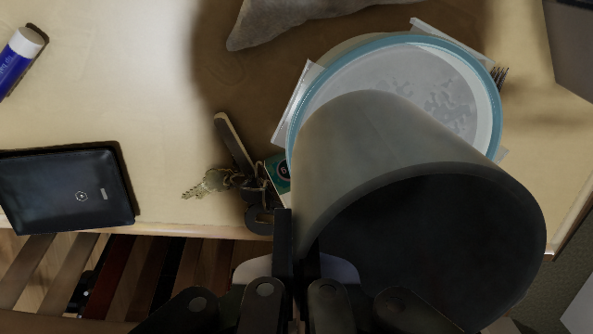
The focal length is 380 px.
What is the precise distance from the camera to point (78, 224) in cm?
37.1

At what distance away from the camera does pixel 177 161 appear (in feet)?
1.197

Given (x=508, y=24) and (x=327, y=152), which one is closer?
(x=327, y=152)

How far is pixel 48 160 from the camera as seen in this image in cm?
33.5

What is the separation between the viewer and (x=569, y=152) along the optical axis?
39.9 centimetres

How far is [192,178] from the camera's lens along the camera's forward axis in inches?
14.77

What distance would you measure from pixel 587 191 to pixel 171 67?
1.508ft

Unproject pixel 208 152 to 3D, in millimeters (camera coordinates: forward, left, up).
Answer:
(363, 83, 14)

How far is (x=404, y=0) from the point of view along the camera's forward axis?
270mm

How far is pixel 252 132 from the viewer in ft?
1.169

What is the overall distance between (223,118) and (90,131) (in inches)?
4.81

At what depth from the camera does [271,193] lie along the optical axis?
38.5cm

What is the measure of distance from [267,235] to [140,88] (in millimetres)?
194

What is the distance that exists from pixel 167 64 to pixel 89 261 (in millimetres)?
1327

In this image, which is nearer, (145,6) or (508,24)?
(145,6)

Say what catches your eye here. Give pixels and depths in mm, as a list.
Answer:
- black wallet [50,192]: 350 mm
- keys [241,159]: 357 mm

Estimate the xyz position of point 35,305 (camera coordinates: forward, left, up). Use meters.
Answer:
(1.478, 1.013, -0.538)

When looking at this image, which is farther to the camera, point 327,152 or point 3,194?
point 3,194
